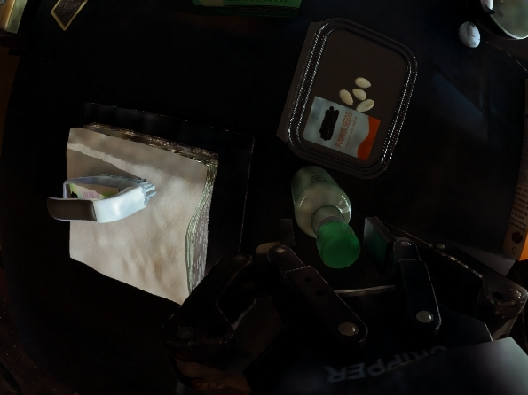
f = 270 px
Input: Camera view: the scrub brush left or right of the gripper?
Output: Left
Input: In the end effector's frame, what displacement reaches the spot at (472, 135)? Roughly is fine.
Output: 9 inches right / 2 inches up / 6 inches forward
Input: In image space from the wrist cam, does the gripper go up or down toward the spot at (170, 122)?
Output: Up
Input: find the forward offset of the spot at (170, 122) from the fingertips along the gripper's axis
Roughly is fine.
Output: Around 4 inches
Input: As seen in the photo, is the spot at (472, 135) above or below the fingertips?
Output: Above
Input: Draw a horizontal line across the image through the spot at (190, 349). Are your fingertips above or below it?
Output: Above
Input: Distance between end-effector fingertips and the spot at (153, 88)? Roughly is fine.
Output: Around 10 inches
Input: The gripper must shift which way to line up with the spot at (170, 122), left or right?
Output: Left
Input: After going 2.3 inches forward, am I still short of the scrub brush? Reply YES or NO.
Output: NO
